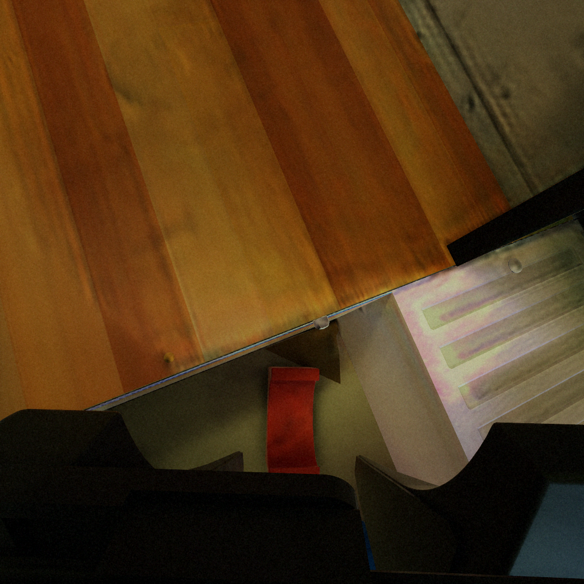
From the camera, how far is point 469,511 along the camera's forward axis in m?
0.057

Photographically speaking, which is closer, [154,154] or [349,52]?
[154,154]

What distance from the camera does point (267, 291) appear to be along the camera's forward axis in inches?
4.91

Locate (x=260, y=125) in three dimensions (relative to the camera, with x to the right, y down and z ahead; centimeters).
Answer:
(-1.5, -8.0, 14.2)

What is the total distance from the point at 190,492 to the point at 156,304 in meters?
0.092

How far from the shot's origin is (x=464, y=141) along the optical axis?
15.9cm

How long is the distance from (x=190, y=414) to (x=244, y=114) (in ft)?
0.587

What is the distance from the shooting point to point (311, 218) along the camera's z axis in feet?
0.444

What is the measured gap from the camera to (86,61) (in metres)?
0.136

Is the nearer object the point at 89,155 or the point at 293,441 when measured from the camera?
the point at 89,155

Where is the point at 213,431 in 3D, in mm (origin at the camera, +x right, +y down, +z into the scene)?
(-52, 91, 193)

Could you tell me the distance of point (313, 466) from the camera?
170 millimetres

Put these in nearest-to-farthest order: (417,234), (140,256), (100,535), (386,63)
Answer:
(100,535)
(140,256)
(417,234)
(386,63)

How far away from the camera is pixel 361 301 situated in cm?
13.0

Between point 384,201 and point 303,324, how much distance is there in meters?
0.073

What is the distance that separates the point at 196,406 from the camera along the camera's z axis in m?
0.195

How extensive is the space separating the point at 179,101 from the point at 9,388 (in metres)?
0.136
